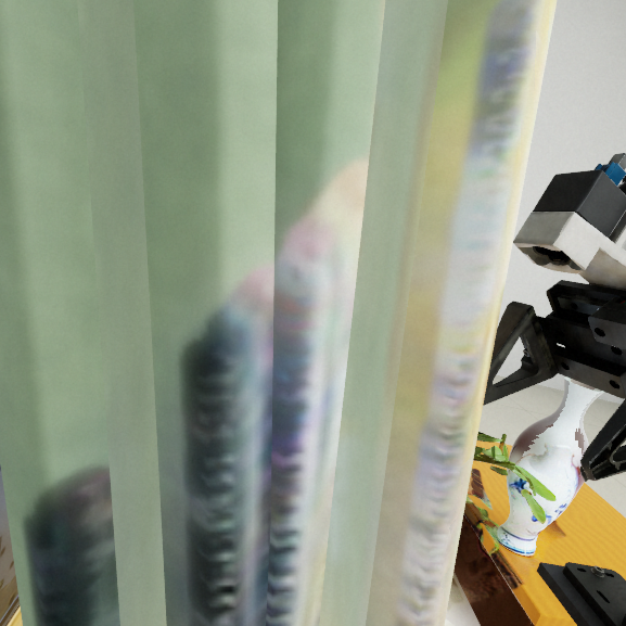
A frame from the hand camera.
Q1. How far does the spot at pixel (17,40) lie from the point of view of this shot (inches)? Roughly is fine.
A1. 1 in.

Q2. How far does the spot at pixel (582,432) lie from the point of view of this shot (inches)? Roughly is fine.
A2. 34 in.

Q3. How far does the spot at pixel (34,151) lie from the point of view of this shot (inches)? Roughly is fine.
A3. 1 in.

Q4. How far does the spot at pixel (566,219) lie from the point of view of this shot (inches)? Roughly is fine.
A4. 9 in.

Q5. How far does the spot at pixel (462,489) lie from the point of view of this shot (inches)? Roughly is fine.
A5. 2 in.

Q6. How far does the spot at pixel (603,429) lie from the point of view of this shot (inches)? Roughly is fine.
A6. 9 in.

